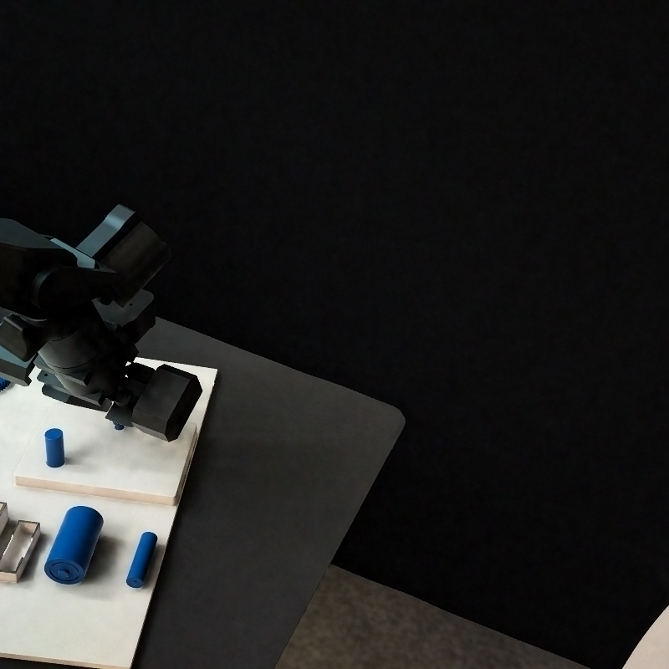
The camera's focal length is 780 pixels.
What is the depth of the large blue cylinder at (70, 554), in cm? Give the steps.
Real size ≈ 6.6 cm
Opposite edges: (59, 582), (90, 507)
Apparent size = √((90 - 59)² + (582 - 507)²) = 81 px
Distance = focal length × real size / apparent size = 780 × 6.6 / 81 = 63.6 cm
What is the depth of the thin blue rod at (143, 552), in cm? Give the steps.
Real size ≈ 5.1 cm
Opposite edges: (132, 587), (151, 532)
Apparent size = √((151 - 132)² + (587 - 532)²) = 58 px
Distance = focal length × real size / apparent size = 780 × 5.1 / 58 = 68.6 cm
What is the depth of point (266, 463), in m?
0.816
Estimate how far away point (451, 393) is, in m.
1.414
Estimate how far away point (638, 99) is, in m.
0.995
